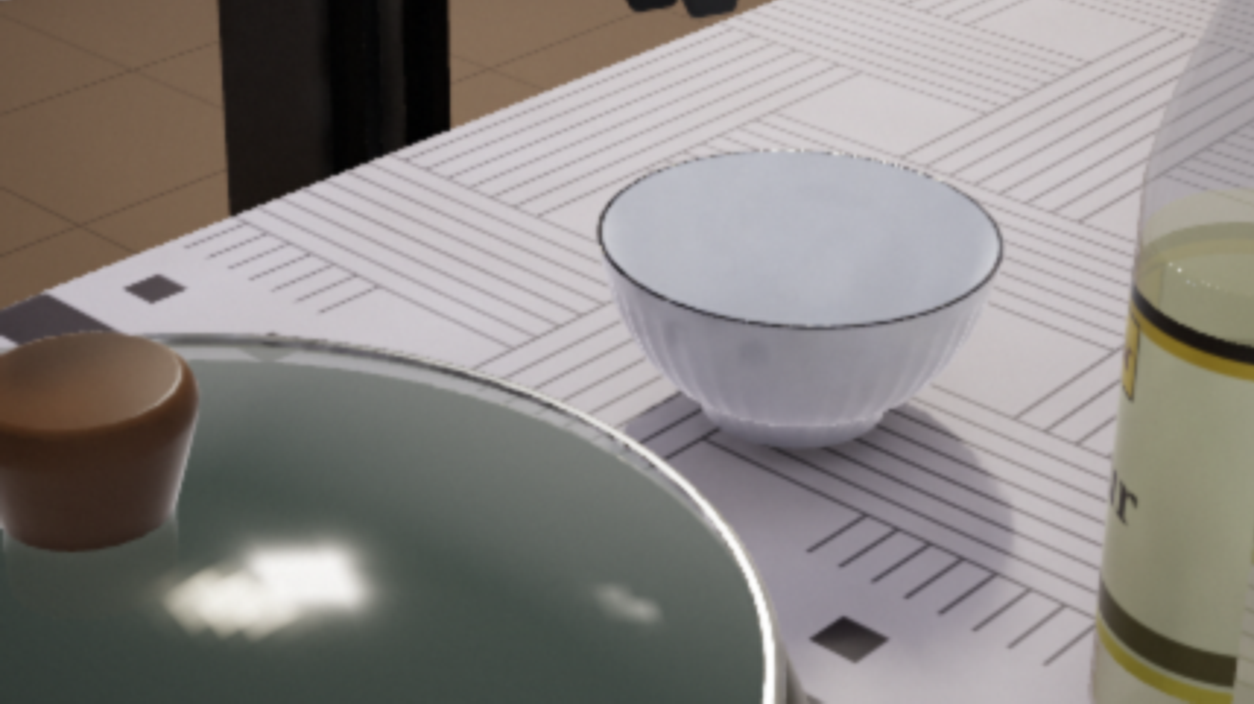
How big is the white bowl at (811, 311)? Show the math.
True size ≈ 10.5 cm
Edge pixels: (611, 297), (990, 297)
Size in pixels = 990 − 611 = 379 px
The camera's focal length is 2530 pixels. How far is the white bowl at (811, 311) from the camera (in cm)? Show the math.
Depth = focal length × true size ÷ size in pixels = 2530 × 10.5 ÷ 379 = 70.1 cm
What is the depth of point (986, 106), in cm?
95.7
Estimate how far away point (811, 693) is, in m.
0.620
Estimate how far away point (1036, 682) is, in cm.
62.8
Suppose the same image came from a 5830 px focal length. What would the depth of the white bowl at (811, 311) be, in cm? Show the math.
Depth = focal length × true size ÷ size in pixels = 5830 × 10.5 ÷ 379 = 161.5 cm
